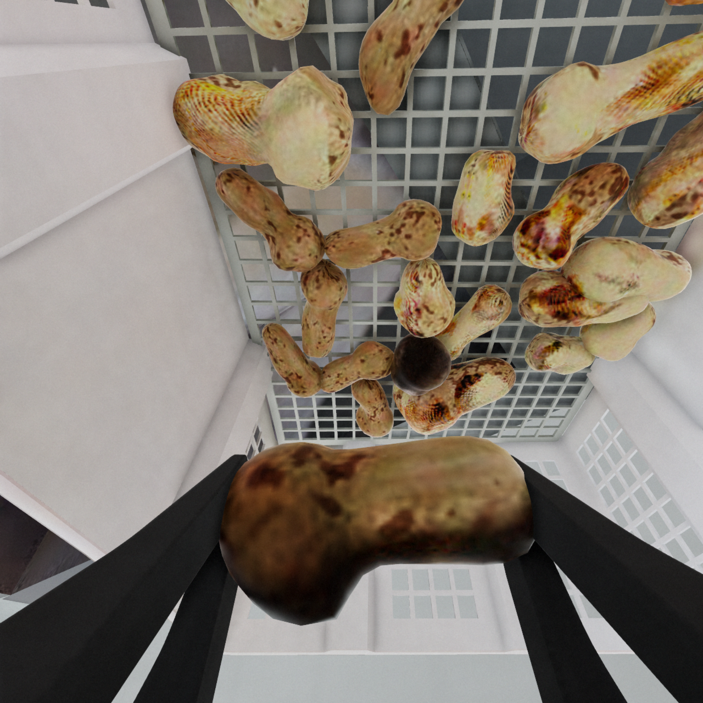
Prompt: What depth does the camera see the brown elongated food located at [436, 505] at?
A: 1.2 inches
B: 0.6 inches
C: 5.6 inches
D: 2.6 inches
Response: D: 2.6 inches

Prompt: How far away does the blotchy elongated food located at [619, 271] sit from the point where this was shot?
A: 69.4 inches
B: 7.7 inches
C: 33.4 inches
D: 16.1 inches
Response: B: 7.7 inches

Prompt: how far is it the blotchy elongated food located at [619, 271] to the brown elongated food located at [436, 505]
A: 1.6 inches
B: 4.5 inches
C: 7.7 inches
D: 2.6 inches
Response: C: 7.7 inches

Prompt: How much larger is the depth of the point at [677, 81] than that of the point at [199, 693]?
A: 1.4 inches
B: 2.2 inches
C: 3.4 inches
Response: C: 3.4 inches

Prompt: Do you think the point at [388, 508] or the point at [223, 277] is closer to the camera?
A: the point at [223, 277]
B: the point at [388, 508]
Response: B: the point at [388, 508]

